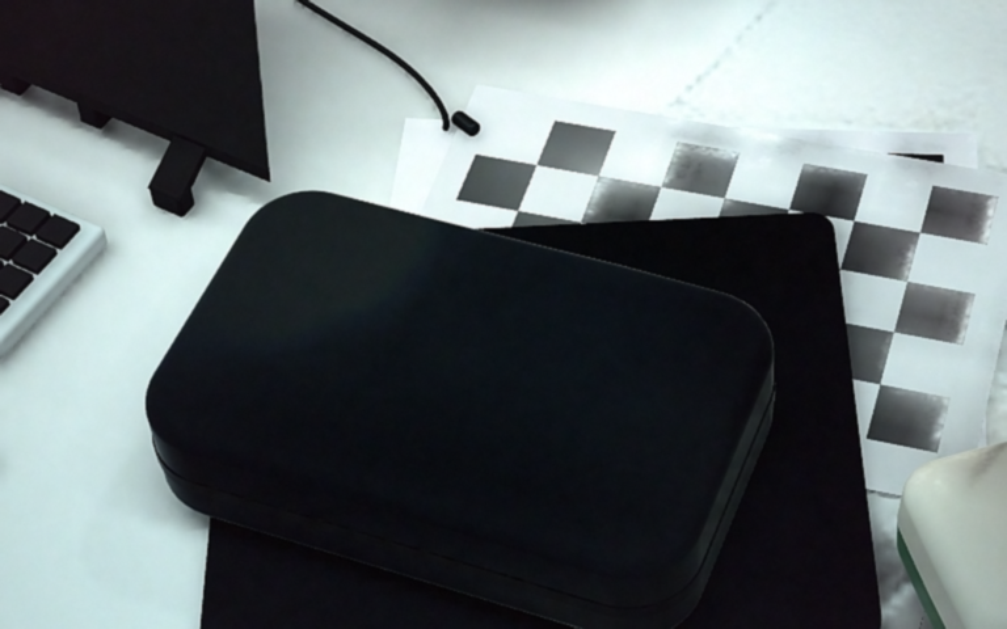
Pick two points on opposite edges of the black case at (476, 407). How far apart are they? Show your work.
Actual size ~ 26.5 cm
Edges: (186, 319), (744, 488)
Size in pixels = sqrt((744 - 186)**2 + (488 - 319)**2) = 583 px
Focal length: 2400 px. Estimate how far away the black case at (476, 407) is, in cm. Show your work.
Distance = focal length * actual size / size in pixels = 2400 * 26.5 / 583 = 109.1 cm
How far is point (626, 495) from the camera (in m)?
1.020
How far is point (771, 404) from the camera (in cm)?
108.9
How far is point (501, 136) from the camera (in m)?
1.254
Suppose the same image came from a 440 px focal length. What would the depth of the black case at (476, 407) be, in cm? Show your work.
Distance = focal length * actual size / size in pixels = 440 * 26.5 / 583 = 20.0 cm
